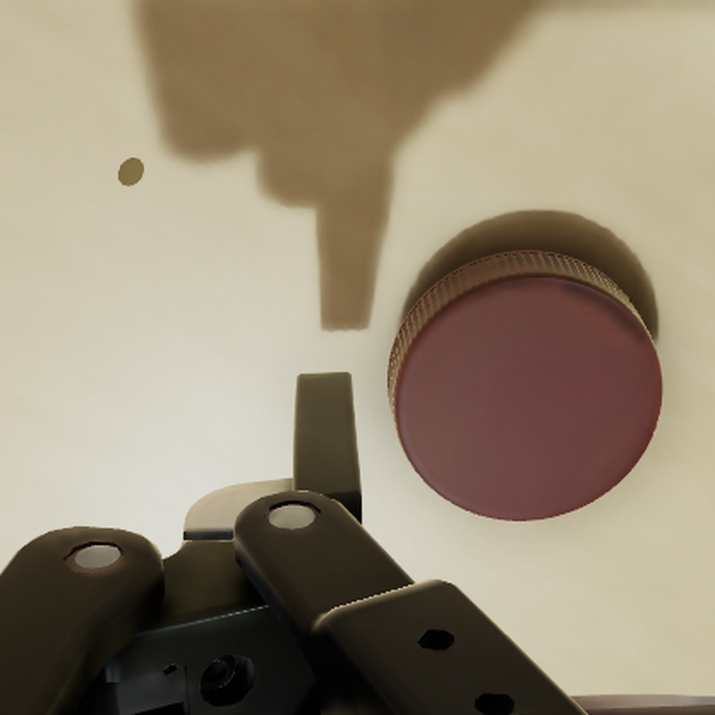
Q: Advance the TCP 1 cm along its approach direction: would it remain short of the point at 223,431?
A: yes
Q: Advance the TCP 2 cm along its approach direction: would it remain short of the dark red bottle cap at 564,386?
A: no
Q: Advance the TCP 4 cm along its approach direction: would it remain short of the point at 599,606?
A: no
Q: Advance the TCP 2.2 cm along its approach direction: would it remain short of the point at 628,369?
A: no
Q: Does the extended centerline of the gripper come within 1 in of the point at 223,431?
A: no
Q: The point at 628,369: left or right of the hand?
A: right
